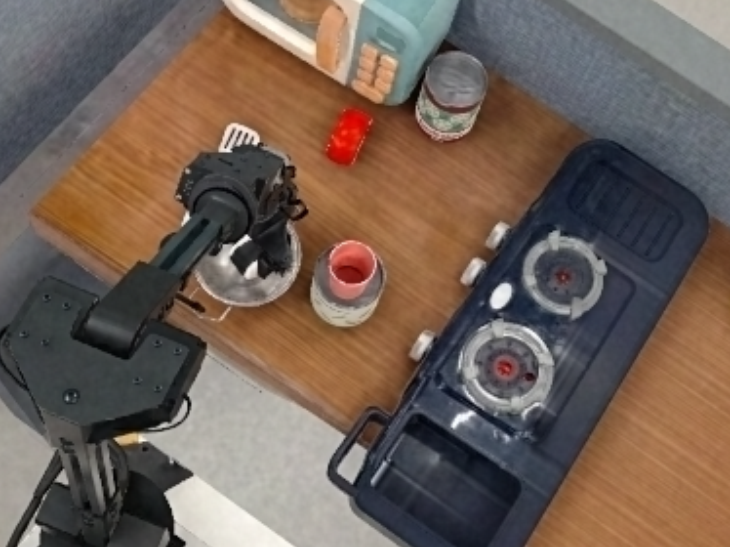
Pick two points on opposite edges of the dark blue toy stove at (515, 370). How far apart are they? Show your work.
Real size ~ 44.2 cm
Opposite edges: (399, 546), (652, 166)
Size in the image = sqrt((652 - 399)**2 + (546 - 166)**2) = 457 px
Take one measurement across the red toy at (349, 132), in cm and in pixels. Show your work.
Real size ~ 5.6 cm
Opposite edges: (337, 161), (359, 111)
Size in the image = sqrt((359 - 337)**2 + (161 - 111)**2) = 55 px
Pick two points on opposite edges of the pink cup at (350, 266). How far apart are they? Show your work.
Real size ~ 5.0 cm
Opposite edges: (336, 294), (362, 244)
Size in the image = sqrt((362 - 336)**2 + (294 - 244)**2) = 56 px
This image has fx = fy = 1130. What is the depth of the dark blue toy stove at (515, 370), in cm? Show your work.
Distance = focal length * real size / size in the image = 1130 * 44.2 / 457 = 109.3 cm
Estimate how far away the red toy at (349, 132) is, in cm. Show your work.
Distance = focal length * real size / size in the image = 1130 * 5.6 / 55 = 115.1 cm
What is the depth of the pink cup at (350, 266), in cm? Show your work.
Distance = focal length * real size / size in the image = 1130 * 5.0 / 56 = 100.9 cm
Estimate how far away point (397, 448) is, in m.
1.009
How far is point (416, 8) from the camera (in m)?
1.033
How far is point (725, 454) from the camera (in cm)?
106.9
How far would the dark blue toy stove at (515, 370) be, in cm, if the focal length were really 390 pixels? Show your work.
Distance = focal length * real size / size in the image = 390 * 44.2 / 457 = 37.7 cm
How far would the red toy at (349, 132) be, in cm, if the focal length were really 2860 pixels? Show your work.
Distance = focal length * real size / size in the image = 2860 * 5.6 / 55 = 291.2 cm
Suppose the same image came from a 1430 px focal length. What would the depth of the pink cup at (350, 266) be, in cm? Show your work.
Distance = focal length * real size / size in the image = 1430 * 5.0 / 56 = 127.7 cm
